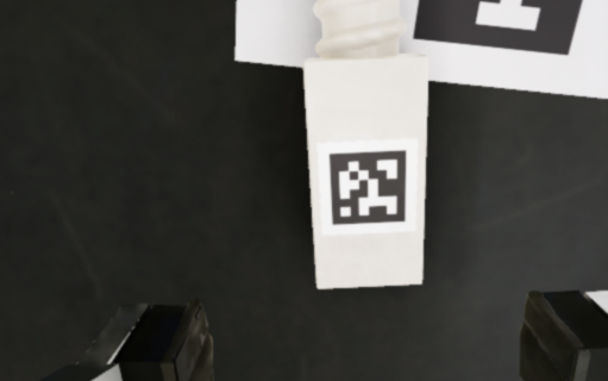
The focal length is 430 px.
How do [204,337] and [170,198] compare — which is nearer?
[204,337]

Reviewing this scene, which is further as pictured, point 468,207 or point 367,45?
point 468,207

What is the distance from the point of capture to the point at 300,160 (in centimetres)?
14.1

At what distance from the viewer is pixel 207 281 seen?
0.514 ft

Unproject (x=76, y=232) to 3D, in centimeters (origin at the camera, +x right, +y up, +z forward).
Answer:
(-7.7, -1.4, 15.2)

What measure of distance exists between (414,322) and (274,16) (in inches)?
4.57

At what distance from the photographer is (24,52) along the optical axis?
0.134 meters

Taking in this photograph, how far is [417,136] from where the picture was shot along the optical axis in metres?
0.107

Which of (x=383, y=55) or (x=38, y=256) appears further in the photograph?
(x=38, y=256)

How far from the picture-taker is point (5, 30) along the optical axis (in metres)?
0.133

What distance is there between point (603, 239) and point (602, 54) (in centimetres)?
6.3

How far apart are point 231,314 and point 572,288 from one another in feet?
0.411

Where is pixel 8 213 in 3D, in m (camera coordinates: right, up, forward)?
(-0.098, -0.008, 0.151)

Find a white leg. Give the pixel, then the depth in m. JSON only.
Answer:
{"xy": [363, 237], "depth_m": 0.116}

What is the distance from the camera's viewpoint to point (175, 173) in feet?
0.473

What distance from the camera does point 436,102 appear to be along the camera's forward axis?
0.438ft

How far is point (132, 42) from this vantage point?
13.2cm
